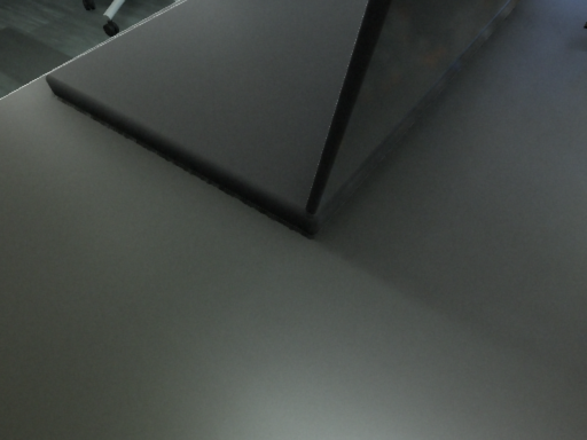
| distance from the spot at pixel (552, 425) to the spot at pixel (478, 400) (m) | 0.024 |
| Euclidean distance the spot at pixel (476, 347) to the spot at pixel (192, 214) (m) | 0.150 |
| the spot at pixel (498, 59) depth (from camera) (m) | 0.289 |
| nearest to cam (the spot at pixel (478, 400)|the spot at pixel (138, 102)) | spot at pixel (478, 400) |
